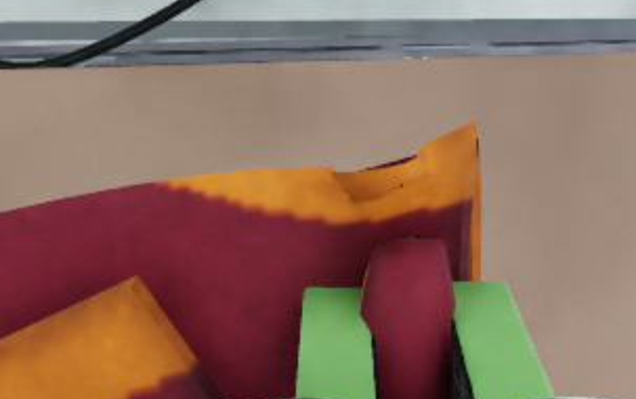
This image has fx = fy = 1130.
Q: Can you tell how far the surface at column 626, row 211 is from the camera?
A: About 18.4 inches.
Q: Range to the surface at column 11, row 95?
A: About 16.8 inches.
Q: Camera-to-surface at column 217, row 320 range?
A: About 6.0 inches.
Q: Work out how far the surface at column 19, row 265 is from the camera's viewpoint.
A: About 6.1 inches.
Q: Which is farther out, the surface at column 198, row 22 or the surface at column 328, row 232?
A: The surface at column 198, row 22.
